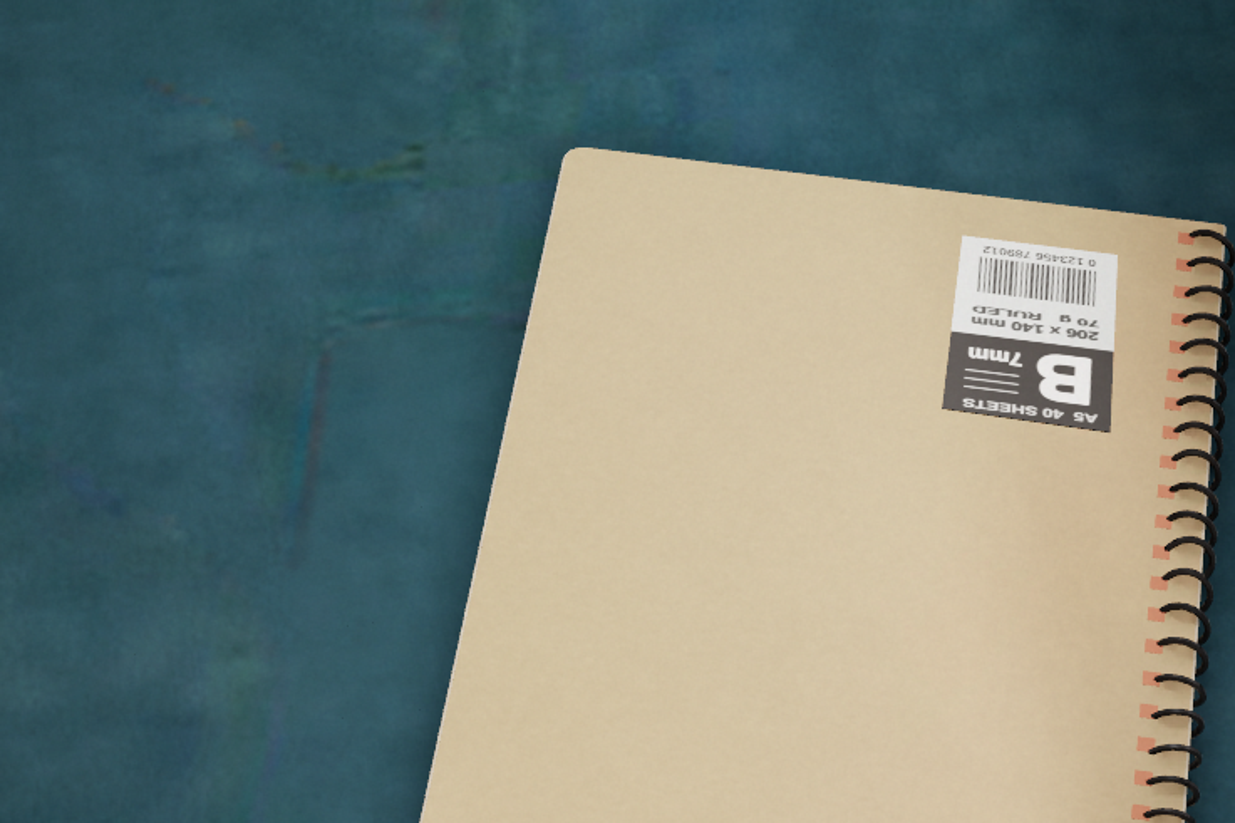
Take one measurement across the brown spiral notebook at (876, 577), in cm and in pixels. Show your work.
Actual size ≈ 15.1 cm
Edge pixels: (484, 520), (1211, 626)
Size in the image = √((1211 − 484)² + (626 − 520)²) = 735 px
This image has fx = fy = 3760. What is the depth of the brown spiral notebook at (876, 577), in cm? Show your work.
Depth = focal length × actual size ÷ size in the image = 3760 × 15.1 ÷ 735 = 77.2 cm
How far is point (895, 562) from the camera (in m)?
0.77
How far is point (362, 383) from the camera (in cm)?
80.9
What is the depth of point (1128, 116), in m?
0.88
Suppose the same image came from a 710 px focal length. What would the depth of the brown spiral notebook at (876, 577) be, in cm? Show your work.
Depth = focal length × actual size ÷ size in the image = 710 × 15.1 ÷ 735 = 14.6 cm
